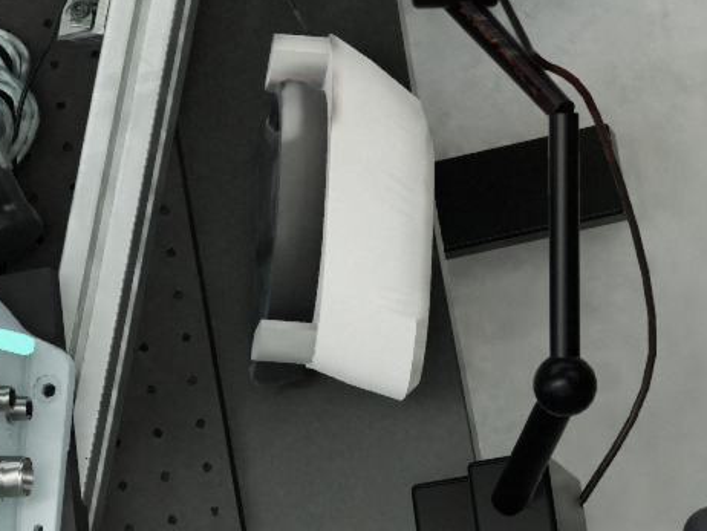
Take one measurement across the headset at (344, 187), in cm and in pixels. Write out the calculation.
Real size ≈ 18.0 cm
Opposite edges: (337, 379), (350, 47)
Apparent size = √((350 − 337)² + (379 − 47)²) = 332 px
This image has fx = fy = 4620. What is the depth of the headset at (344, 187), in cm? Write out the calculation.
Depth = focal length × real size ÷ apparent size = 4620 × 18.0 ÷ 332 = 250.5 cm
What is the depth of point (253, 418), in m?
2.600
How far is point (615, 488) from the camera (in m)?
3.253
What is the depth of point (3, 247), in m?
2.617
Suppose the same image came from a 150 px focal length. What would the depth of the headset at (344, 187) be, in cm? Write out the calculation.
Depth = focal length × real size ÷ apparent size = 150 × 18.0 ÷ 332 = 8.1 cm
